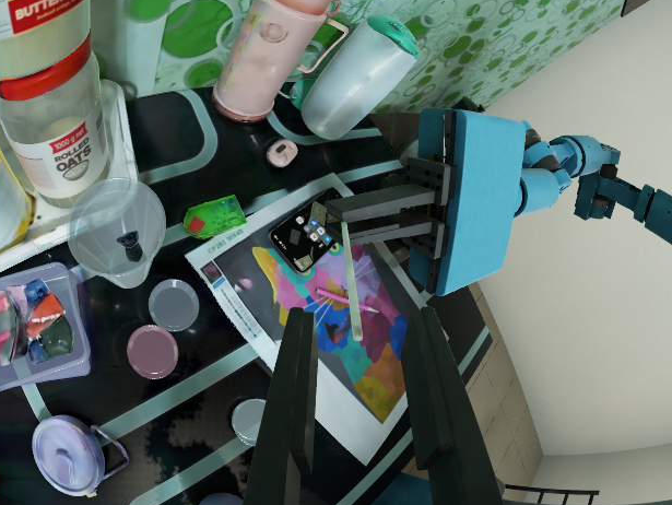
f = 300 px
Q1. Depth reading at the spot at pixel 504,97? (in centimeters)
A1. 145.5 centimeters

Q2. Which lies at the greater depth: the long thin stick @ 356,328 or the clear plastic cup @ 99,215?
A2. the clear plastic cup

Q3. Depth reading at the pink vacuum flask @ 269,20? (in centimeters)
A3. 30.0 centimeters

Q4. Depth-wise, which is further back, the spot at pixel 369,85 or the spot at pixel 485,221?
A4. the spot at pixel 369,85

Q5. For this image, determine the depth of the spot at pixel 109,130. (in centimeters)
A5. 32.7 centimeters

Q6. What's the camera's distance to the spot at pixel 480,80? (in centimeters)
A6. 106.2 centimeters

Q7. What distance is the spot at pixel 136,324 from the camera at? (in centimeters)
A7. 28.7 centimeters

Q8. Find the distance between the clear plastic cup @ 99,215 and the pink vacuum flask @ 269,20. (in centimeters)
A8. 31.2 centimeters

